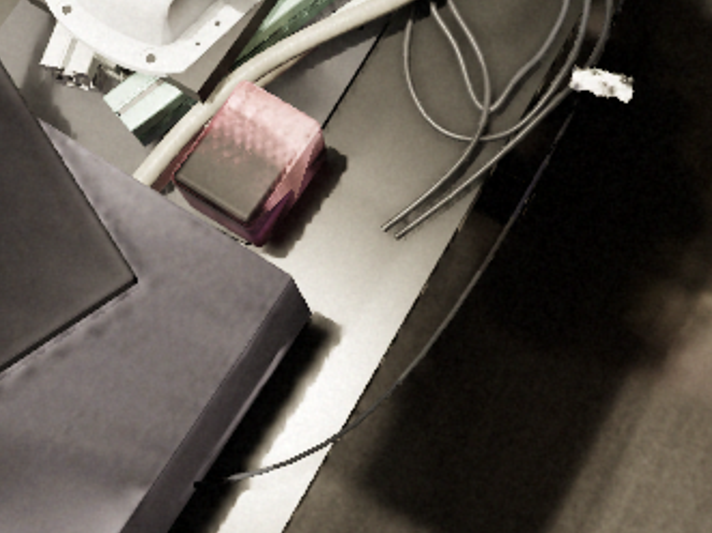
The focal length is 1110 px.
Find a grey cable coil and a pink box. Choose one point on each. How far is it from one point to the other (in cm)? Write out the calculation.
Grey cable coil: pixel (584, 80), depth ≈ 87.8 cm
Pink box: pixel (244, 140), depth ≈ 81.2 cm
Difference across the image ≈ 26.2 cm
Depth difference = 87.8 - 81.2 = 6.6 cm
Distance = √(difference across the image² + depth difference²) = √(26.2² + 6.6²) = 27.0 cm
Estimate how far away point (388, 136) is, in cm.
89.5
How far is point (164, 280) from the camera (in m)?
0.73
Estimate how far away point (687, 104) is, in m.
1.82
